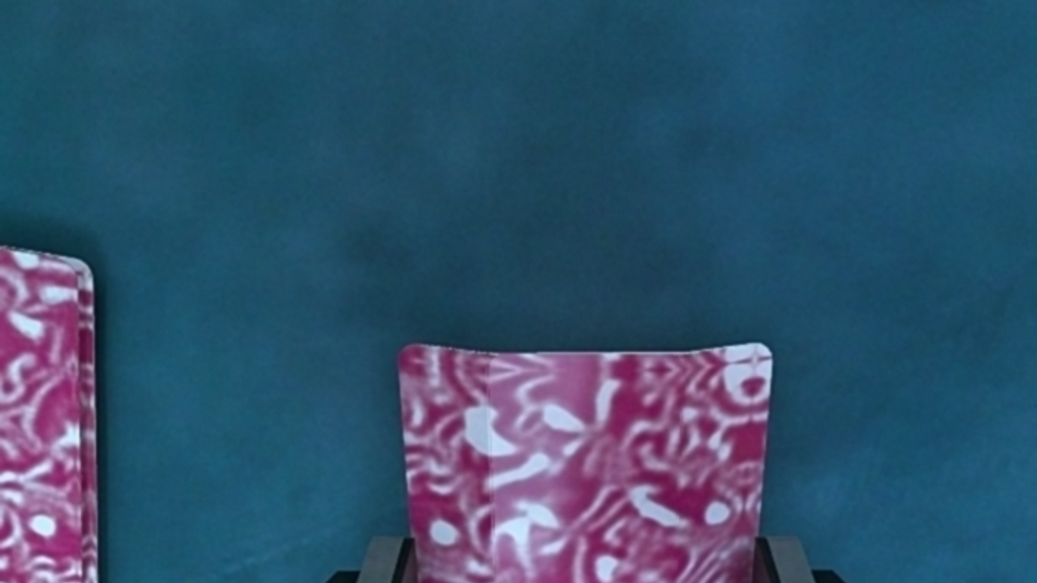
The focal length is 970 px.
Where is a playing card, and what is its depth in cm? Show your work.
Pixel: (532, 535)
Opposite edges: (415, 539), (754, 539)
Size in pixels = 754 - 415 = 339 px
Physical size: about 5.4 cm
Depth = focal length * physical size / size in pixels = 970 * 5.4 / 339 = 15.5 cm
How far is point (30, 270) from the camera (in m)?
0.163
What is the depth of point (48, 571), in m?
0.185
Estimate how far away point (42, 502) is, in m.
0.180
